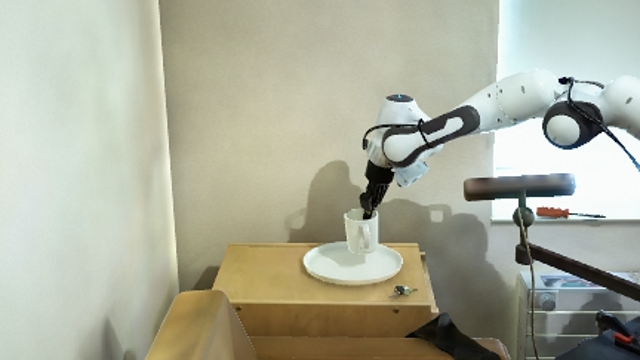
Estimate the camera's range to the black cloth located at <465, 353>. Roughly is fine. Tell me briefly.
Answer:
That's 1.8 meters.
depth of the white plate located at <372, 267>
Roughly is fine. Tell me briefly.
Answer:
Approximately 2.2 meters.
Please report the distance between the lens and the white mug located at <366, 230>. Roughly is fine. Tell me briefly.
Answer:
Maybe 2.1 meters.
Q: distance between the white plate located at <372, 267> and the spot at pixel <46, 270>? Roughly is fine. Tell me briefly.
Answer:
I'd say 1.0 meters.
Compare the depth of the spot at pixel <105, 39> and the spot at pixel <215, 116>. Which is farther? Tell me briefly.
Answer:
The spot at pixel <215, 116> is farther.
